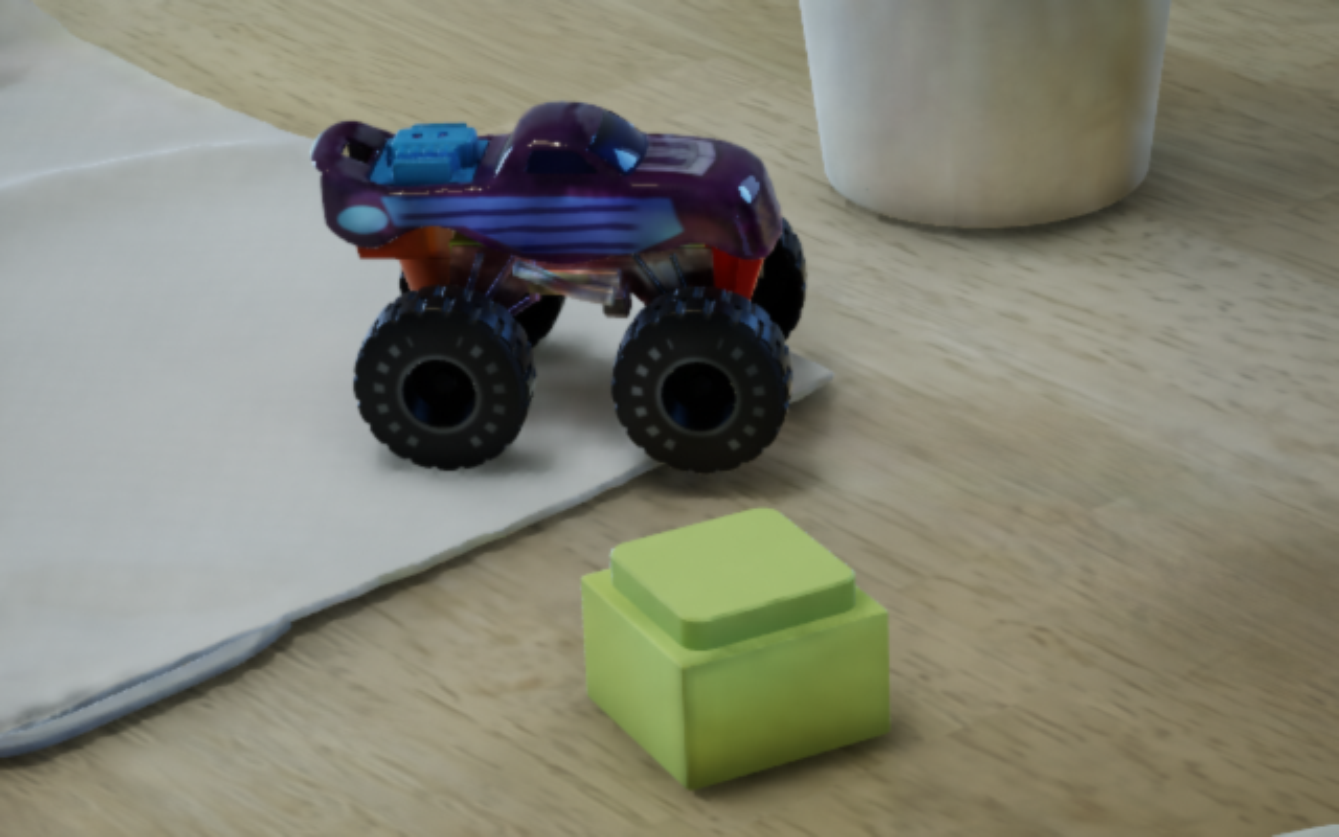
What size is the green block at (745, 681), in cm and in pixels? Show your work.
Real span ≈ 3.7 cm
Edges: (700, 523), (770, 767)
Apparent span = sqrt((770 - 700)^2 + (767 - 523)^2) = 254 px
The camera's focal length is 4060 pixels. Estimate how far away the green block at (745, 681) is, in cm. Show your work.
Distance = focal length * real span / apparent span = 4060 * 3.7 / 254 = 59.1 cm
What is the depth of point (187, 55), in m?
0.823
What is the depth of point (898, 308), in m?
0.692
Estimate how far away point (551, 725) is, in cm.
56.5
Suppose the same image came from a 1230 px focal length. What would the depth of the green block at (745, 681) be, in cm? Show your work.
Distance = focal length * real span / apparent span = 1230 * 3.7 / 254 = 17.9 cm
